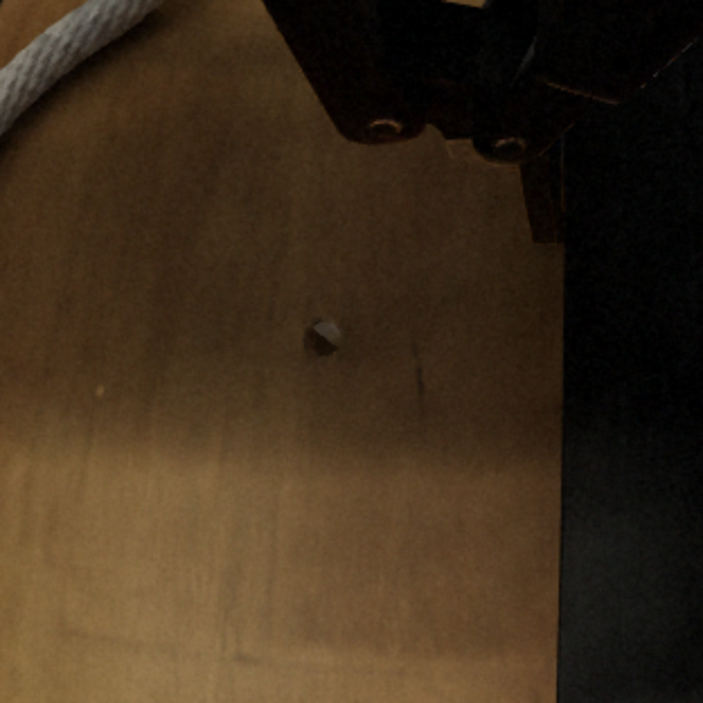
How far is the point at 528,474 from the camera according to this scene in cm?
18.0

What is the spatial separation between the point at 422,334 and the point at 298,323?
0.032 metres

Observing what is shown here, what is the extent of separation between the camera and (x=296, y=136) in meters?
0.223

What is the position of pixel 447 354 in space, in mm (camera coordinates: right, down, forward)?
(23, 1, 194)

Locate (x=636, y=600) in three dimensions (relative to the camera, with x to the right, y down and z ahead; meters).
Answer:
(0.039, 0.037, 0.107)

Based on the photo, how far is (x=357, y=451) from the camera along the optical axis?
0.193 meters

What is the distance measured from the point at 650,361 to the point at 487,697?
0.095 metres

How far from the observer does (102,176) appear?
237 millimetres

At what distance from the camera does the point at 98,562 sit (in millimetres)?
202

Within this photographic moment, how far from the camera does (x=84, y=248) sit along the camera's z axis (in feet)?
0.758

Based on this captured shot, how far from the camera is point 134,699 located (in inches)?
7.44

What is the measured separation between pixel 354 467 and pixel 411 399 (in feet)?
0.069

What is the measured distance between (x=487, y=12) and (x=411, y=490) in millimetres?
111

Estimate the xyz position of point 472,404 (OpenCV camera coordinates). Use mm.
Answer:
(28, 13, 189)

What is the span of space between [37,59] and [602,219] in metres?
0.204

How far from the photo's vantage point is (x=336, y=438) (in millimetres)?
195

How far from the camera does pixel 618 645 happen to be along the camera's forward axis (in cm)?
10.6
